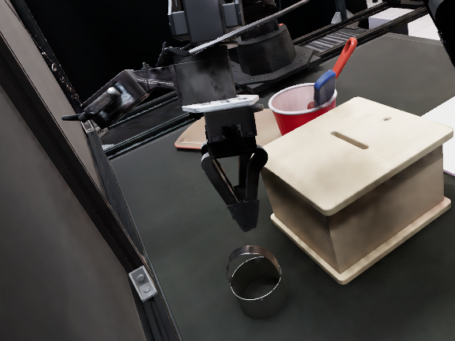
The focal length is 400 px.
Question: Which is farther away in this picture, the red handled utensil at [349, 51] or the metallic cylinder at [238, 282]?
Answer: The red handled utensil.

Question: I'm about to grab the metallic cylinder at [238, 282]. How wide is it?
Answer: Roughly 56 mm.

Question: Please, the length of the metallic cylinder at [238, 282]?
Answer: Roughly 79 mm.

